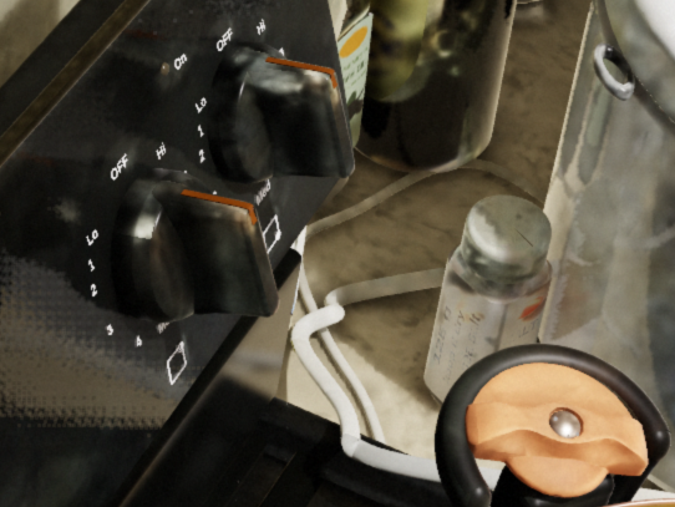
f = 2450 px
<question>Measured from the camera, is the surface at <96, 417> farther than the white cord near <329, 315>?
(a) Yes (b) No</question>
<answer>(b)</answer>
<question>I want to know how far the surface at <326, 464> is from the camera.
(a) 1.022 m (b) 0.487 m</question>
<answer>(a)</answer>
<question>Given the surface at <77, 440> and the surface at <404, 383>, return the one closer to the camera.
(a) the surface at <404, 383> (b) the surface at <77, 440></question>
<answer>(b)</answer>
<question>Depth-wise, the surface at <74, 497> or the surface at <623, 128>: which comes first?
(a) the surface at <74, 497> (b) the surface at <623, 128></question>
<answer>(a)</answer>
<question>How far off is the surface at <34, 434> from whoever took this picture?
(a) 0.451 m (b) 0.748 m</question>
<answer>(b)</answer>
